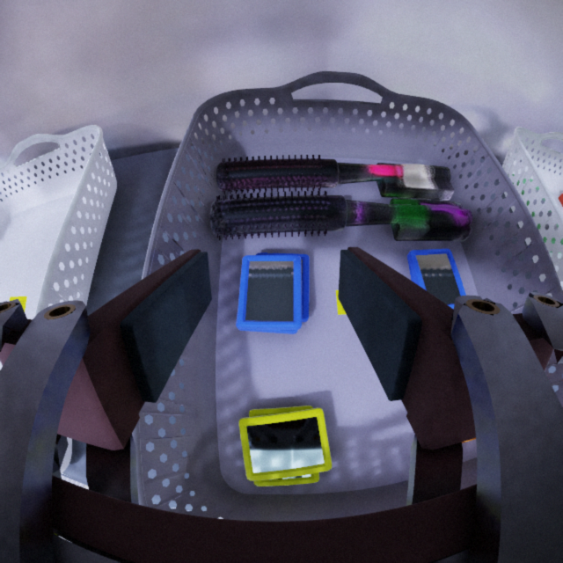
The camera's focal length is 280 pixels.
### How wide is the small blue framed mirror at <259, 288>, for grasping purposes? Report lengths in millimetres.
Close to 41 mm.

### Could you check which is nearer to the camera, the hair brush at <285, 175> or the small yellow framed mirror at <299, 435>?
The small yellow framed mirror is in front.

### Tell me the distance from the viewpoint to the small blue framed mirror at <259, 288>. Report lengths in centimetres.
Somewhere near 18.7 cm.

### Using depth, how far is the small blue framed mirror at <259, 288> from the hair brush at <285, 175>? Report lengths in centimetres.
Around 10.8 cm, point to point.

